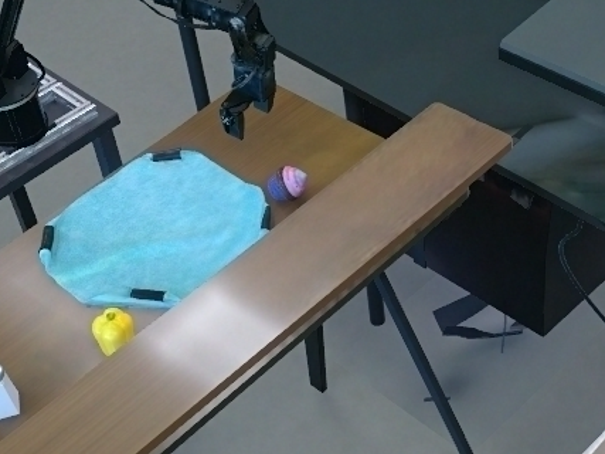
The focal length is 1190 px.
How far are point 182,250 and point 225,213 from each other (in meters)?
0.087

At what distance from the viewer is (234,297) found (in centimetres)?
135.4

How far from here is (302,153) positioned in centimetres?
172.5

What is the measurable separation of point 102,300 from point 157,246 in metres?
0.116

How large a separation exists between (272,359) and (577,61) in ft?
2.542

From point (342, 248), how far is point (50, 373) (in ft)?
1.312

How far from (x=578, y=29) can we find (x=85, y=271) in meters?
0.913

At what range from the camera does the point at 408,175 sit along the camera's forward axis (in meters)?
1.470

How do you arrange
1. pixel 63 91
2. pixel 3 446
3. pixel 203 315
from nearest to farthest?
pixel 3 446, pixel 203 315, pixel 63 91

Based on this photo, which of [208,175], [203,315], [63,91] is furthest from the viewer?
[63,91]

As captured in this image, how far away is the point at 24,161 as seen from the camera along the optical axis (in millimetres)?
1753

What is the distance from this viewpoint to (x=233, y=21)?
4.661ft

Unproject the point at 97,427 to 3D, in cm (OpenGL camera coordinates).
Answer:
(-21.4, -20.9, -124.1)

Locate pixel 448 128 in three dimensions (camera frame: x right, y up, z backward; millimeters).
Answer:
(187, 126, -1527)

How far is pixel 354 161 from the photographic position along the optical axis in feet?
5.577

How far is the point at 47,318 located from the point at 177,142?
0.368 metres

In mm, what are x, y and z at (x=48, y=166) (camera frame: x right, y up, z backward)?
(-375, 89, -1763)

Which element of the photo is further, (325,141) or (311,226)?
(325,141)

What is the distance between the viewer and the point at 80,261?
5.275 feet

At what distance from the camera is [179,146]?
1.771 meters

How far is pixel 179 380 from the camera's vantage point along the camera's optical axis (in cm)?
127.4

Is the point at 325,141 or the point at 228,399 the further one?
the point at 325,141

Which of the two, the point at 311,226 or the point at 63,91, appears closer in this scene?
the point at 311,226
